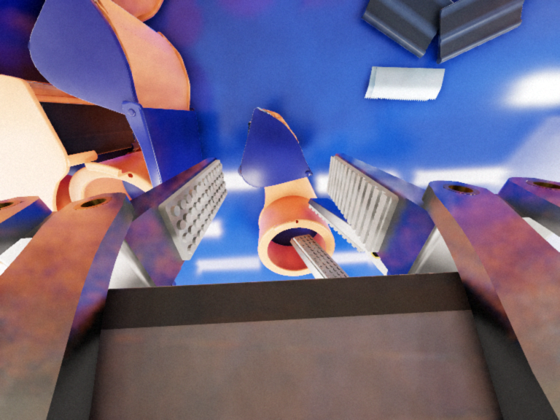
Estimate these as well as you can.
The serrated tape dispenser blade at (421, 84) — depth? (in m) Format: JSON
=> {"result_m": 0.128}
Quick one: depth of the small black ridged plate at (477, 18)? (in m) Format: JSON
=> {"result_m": 0.111}
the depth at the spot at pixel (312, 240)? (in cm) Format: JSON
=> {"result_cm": 15.8}
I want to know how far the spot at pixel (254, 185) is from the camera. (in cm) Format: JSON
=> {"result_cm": 10.7}
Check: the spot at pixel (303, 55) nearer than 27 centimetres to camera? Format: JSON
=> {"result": true}
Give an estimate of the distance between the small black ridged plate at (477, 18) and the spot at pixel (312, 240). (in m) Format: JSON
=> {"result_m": 0.198}
